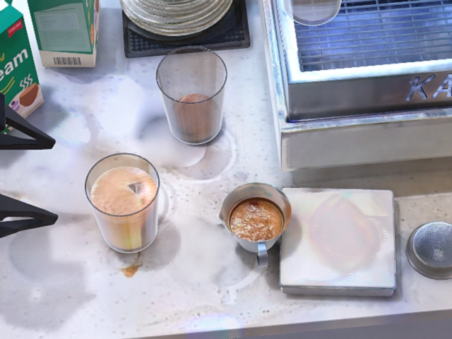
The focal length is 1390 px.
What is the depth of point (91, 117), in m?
1.593
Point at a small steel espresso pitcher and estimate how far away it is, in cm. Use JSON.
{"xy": [250, 215], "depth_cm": 148.1}
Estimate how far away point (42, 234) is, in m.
1.511
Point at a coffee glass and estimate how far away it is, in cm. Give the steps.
Pixel: (132, 203)
Edges: (122, 152), (122, 252)
Size in the image = 252 − 152 = 100 px
Actual size ≈ 11.0 cm
Distance = focal length × actual size / size in the image = 1390 × 11.0 / 100 = 152.9 cm
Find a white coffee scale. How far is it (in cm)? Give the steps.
Pixel: (316, 248)
Edges: (280, 240), (394, 243)
Size in the image = √((394 − 280)² + (243 − 240)²) = 114 px
Actual size ≈ 12.0 cm
Distance = focal length × actual size / size in the image = 1390 × 12.0 / 114 = 146.3 cm
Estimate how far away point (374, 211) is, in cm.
149.0
